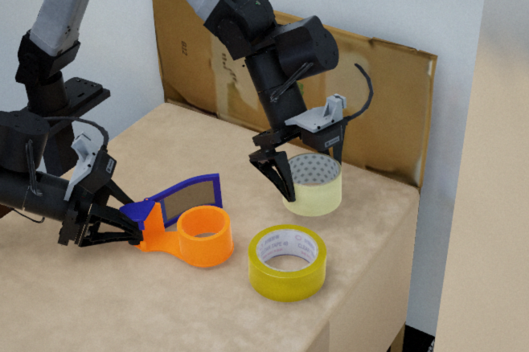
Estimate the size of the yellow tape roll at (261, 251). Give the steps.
True size ≈ 10.0 cm
Opposite edges: (248, 263), (325, 263)
Apparent size = 325 - 248 = 77 px
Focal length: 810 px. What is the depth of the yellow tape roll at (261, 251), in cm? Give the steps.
Distance from the camera = focal length × true size / apparent size = 810 × 10.0 / 77 = 105.2 cm
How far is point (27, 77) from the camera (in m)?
1.286
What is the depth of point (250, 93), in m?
1.332
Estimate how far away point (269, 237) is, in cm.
108.6
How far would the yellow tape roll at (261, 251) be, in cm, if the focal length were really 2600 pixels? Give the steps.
Distance from the camera = focal length × true size / apparent size = 2600 × 10.0 / 77 = 337.7 cm
